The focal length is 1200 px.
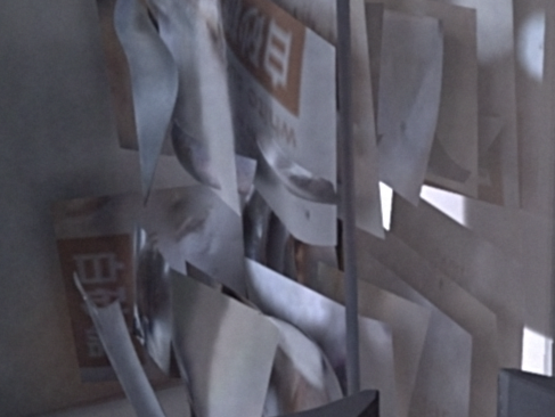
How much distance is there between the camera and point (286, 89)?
218 millimetres

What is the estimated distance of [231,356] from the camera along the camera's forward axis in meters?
0.251

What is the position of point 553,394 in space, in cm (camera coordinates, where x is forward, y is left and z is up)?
(12.8, -3.0, -2.0)

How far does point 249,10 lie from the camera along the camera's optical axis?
0.765 feet

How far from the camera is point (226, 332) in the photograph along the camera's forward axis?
0.254 metres

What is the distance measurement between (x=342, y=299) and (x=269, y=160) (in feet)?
0.177

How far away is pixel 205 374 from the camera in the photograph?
26.1 centimetres

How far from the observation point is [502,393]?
0.171 m

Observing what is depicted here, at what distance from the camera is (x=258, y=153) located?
0.239 m

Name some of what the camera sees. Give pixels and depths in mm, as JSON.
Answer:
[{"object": "sugar sachet", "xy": [160, 82], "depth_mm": 260}]

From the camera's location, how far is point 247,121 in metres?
0.241

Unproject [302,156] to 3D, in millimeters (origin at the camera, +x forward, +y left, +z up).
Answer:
(218, -5, 9)

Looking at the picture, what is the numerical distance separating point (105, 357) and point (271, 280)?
7.4 centimetres
